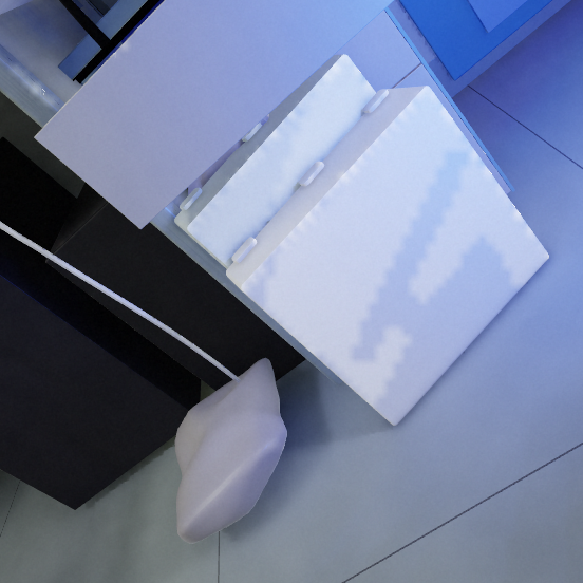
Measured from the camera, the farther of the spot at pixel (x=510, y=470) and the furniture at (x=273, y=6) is the spot at pixel (x=510, y=470).
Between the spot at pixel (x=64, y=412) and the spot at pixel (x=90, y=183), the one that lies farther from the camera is the spot at pixel (x=64, y=412).
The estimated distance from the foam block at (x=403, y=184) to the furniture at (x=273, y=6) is 27.3 centimetres.
